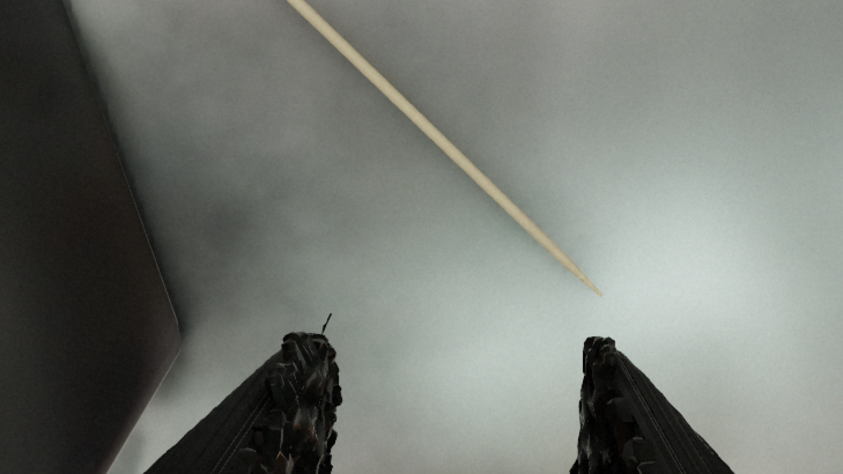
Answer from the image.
(1) Is the thin wooden stick left or right of the robot hand?
1) left
2) right
Solution: 1
(2) Is the thin wooden stick still farther away than 6 cm along the line the tool tip is pointing?
1) No
2) Yes
Solution: 2
